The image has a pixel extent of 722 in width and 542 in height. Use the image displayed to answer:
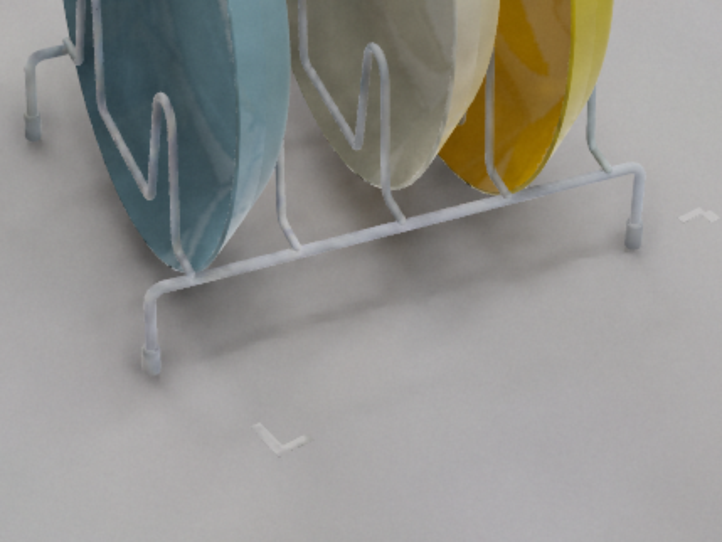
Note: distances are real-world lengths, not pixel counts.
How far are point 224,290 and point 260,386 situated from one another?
0.05 m

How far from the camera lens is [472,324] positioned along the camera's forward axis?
1.25 meters

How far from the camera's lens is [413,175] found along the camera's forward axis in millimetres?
1221

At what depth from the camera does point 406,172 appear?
1.24 m

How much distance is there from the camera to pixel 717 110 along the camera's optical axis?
1352mm

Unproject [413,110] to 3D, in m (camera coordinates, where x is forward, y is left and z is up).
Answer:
(1.272, -0.020, 0.061)

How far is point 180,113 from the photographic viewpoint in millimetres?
1278

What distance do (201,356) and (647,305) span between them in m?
0.17

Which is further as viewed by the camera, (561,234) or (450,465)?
(561,234)

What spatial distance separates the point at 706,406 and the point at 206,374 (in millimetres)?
183

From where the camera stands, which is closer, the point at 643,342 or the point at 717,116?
the point at 643,342

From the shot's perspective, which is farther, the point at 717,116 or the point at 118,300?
the point at 717,116

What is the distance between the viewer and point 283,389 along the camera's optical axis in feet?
4.02

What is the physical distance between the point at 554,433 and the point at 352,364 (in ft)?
0.26

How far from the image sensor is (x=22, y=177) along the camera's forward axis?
4.299ft

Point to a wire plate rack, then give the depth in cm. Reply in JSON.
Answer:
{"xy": [152, 362], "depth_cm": 122.4}

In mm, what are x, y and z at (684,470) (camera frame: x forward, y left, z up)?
(1202, -115, -71)

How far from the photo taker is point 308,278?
4.172 ft
